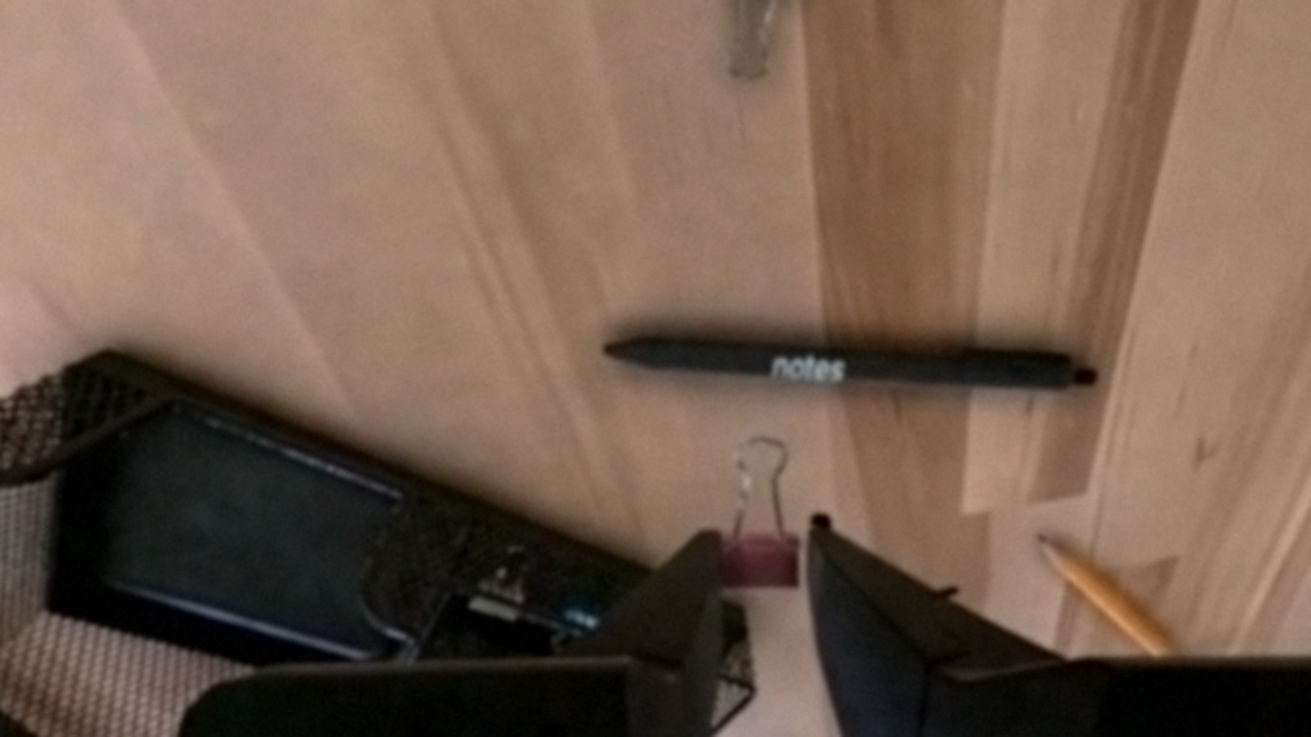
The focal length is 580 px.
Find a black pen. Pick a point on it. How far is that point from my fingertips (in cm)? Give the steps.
Where the fingertips would meet: pixel (758, 551), depth ≈ 11.1 cm
Black pen: pixel (902, 369), depth ≈ 16.1 cm
Forward = object depth - fingertip depth = 16.1 - 11.1 = 5.0 cm
Right of the fingertips ≈ 4.3 cm
Down from the fingertips ≈ -4.1 cm
Straight-line distance = √(forward² + right² + down²) = √(5.0² + 4.3² + (-4.1)²) = 7.8 cm
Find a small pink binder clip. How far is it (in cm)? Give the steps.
Location: (781, 562)
Edges: (761, 437), (761, 590)
Span in the image = 590 - 437 = 153 px
True span ≈ 2.8 cm
Depth = focal length · true span / span in the image = 580 · 2.8 / 153 = 10.6 cm
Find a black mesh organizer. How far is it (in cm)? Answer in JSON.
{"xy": [379, 554], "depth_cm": 14.8}
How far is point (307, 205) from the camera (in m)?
0.14
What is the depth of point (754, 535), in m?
0.11
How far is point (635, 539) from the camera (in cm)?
19.9
